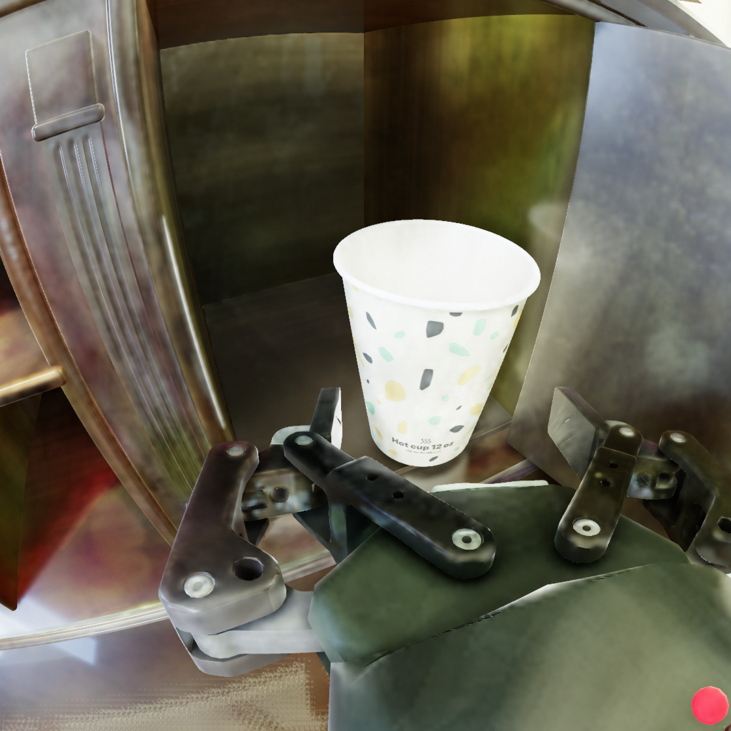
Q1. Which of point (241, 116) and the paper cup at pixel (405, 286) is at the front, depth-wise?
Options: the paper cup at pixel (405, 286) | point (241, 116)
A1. the paper cup at pixel (405, 286)

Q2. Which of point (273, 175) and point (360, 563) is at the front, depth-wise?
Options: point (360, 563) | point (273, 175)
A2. point (360, 563)

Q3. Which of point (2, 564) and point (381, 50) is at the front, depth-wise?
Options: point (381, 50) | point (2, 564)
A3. point (2, 564)

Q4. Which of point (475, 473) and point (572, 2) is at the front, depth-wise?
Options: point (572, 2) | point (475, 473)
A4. point (572, 2)

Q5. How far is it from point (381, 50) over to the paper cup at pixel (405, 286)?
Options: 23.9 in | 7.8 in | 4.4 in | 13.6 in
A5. 7.8 in

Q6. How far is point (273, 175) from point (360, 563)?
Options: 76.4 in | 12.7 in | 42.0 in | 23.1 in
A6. 12.7 in

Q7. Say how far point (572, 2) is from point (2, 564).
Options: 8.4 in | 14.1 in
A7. 14.1 in

